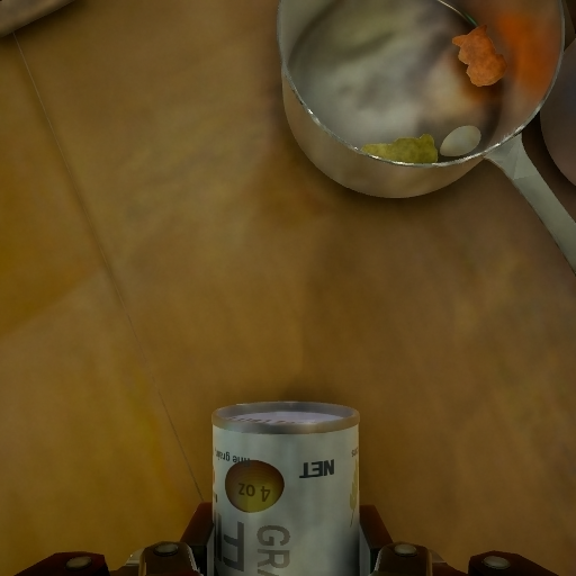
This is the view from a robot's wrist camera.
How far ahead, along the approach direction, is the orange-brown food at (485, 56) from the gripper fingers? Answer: 0.6 in
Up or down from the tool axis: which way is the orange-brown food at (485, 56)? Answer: up
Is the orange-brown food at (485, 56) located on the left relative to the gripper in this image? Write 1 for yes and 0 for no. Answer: 0
